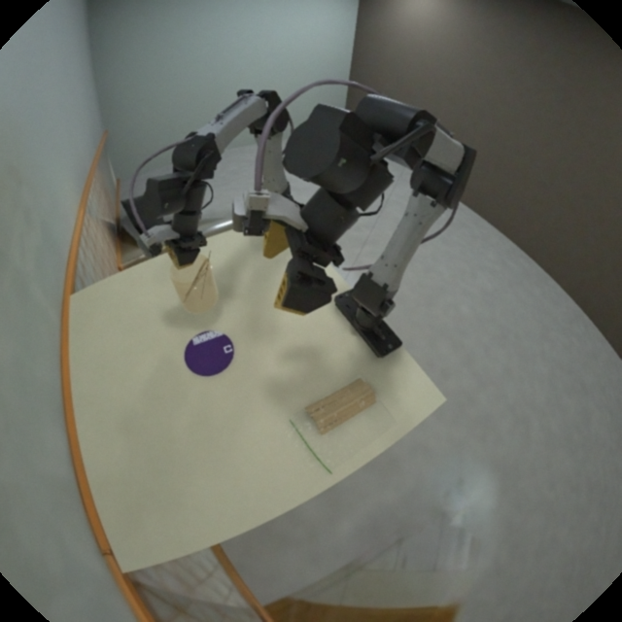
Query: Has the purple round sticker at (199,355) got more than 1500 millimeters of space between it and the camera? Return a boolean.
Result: false
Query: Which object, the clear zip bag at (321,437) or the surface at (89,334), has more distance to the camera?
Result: surface at (89,334)
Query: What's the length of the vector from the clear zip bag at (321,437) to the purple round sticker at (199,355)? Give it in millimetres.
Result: 322
